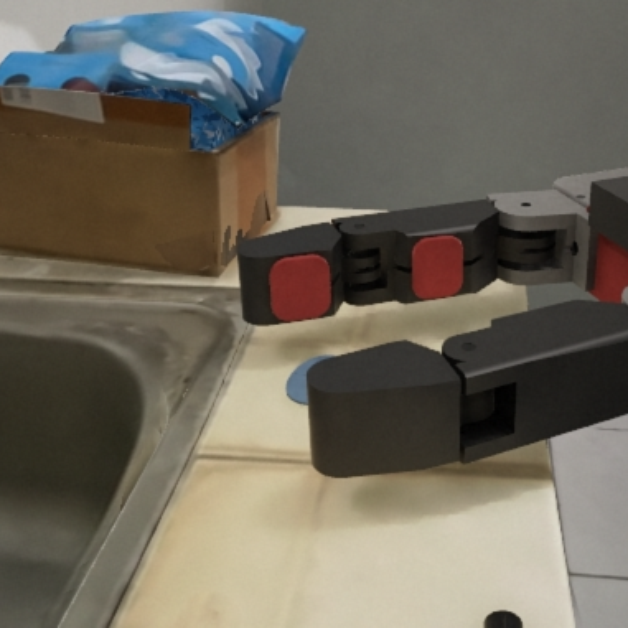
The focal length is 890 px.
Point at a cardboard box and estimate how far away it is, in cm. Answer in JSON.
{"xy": [30, 185], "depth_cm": 56.4}
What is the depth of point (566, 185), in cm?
51.2
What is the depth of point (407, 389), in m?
0.33
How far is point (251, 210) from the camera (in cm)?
59.6
